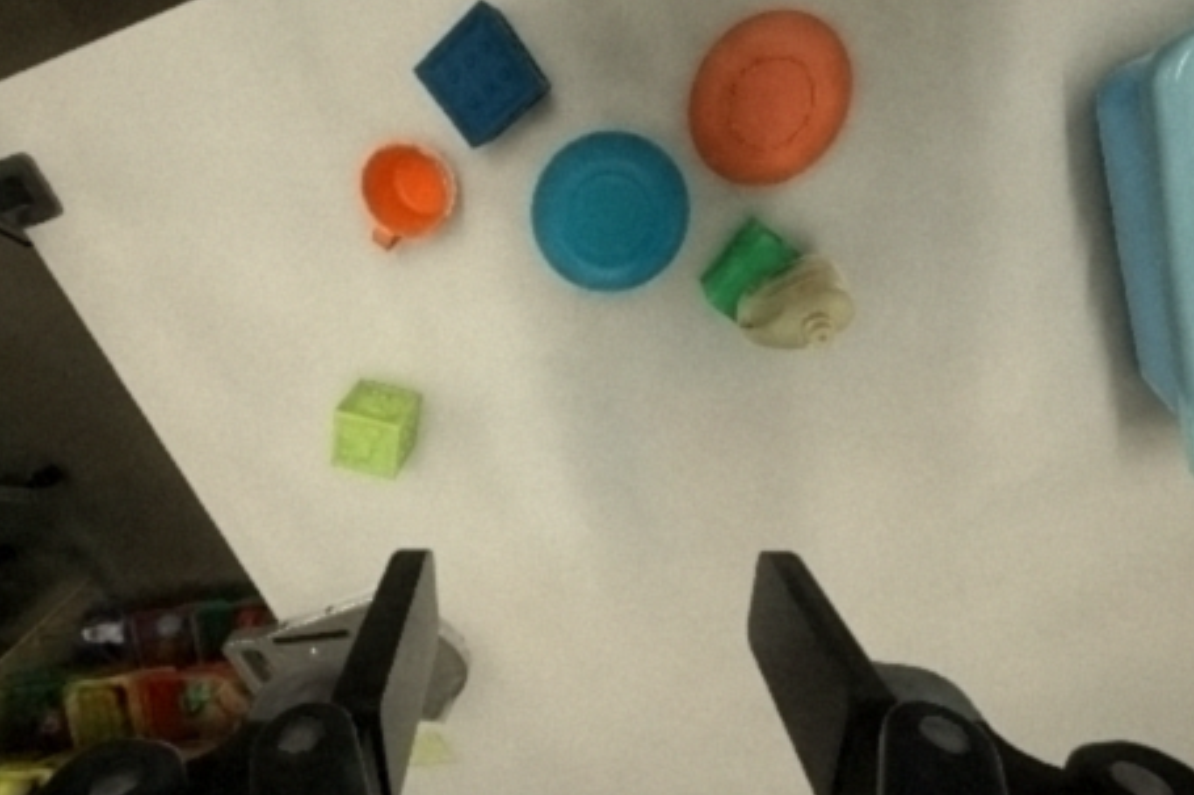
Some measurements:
Work out how far the orange plate at (775, 108) is from the camera's viewpoint. In inches, please. Roughly is fine. 15 inches
Estimate the blue dish at (617, 200)'s real width, not how big it looks in the image. In inches, please. Roughly is fine. 4 inches
Before I pick it up, is the dark blue block at (489, 59) wider than 4 inches? no
Could you estimate how far the green block at (772, 253) is from the camera? In inches, please. Roughly is fine. 15 inches
